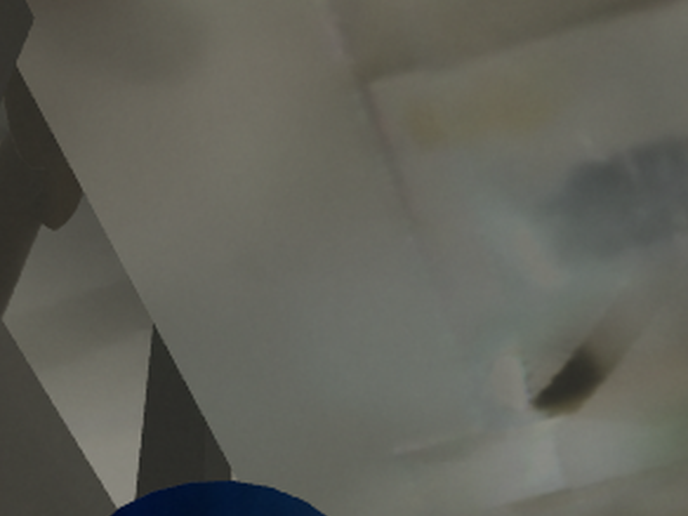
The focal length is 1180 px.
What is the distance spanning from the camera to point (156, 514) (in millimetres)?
99

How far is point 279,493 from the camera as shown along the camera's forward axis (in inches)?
4.01

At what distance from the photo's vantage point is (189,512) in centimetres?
9.8

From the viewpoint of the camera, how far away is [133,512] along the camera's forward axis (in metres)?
0.10

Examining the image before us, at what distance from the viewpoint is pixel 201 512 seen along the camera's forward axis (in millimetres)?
98

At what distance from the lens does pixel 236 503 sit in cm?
9.9

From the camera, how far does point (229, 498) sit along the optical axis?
0.10 metres

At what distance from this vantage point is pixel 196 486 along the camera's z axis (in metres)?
0.10
